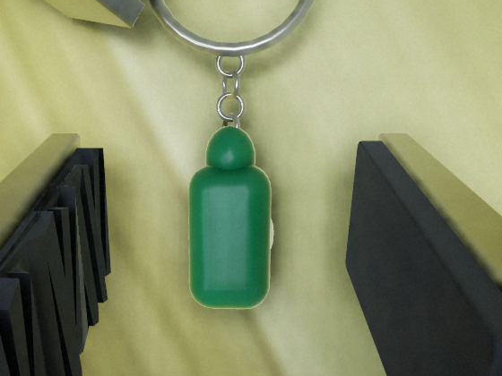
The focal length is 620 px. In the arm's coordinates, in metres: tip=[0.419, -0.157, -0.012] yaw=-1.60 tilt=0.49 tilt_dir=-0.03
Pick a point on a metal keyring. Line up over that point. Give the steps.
Metal keyring: at (181, 37)
Going straight down, the gripper lands at: (228, 209)
Gap right in the image ≈ -0.007 m
Gap up in the image ≈ 0.026 m
Image right, in the arm's axes = (cos(yaw), sin(yaw)) = (cos(-1.60), sin(-1.60)) = (-0.029, -1.000)
Image up, in the arm's axes = (-sin(yaw), cos(yaw)) = (1.000, -0.029)
Move = gap right × image right + gap up × image up = -0.007 × (-0.029, -1.000) + 0.026 × (1.000, -0.029) = (0.026, 0.006) m
Goal = tip + move = (0.419, -0.157) + (0.026, 0.006) = (0.445, -0.151) m
Distance to move = √(0.026² + 0.006²) = 0.027 m
Lined up to begin with (within 0.02 m)? 0.027 ≥ 0.02, so no
